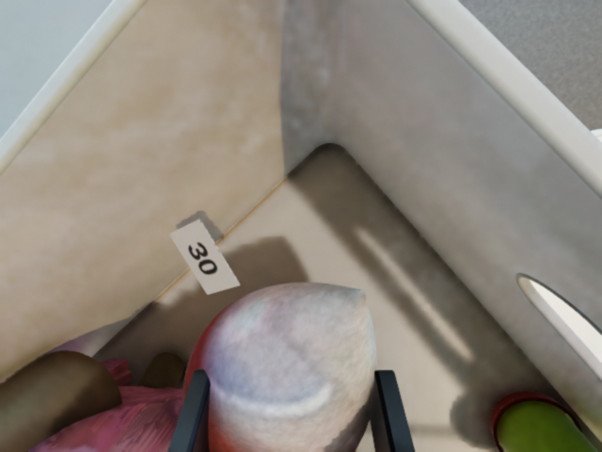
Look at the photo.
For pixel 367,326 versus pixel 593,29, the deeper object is pixel 593,29.
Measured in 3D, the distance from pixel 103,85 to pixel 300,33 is 4.5 cm.
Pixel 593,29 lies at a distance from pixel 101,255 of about 158.1 cm.
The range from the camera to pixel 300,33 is 7.7 cm.
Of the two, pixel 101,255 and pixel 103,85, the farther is pixel 101,255.
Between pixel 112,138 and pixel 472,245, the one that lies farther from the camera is pixel 472,245.
